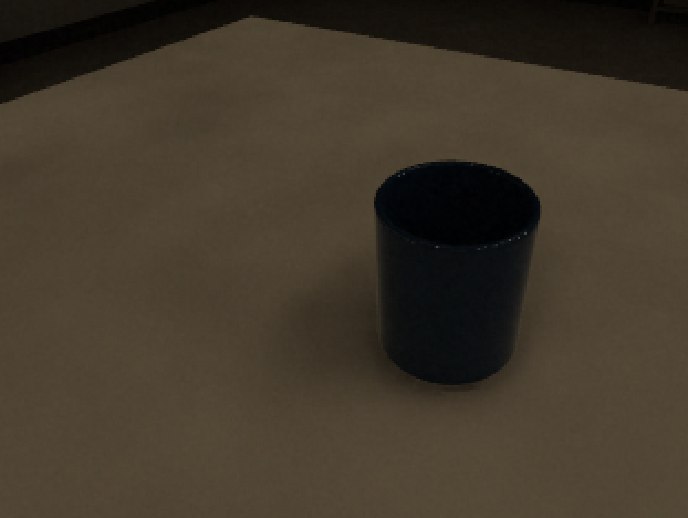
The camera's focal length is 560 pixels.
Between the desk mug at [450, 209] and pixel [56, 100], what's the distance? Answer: Roughly 52.2 centimetres in a straight line.
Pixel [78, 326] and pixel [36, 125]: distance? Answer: The distance is about 33.4 centimetres.
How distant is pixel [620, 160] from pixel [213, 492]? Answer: ~42.0 centimetres
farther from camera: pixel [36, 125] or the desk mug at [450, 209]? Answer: That would be pixel [36, 125].
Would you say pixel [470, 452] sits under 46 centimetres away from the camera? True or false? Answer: true
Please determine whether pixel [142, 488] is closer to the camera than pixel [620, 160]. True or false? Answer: true
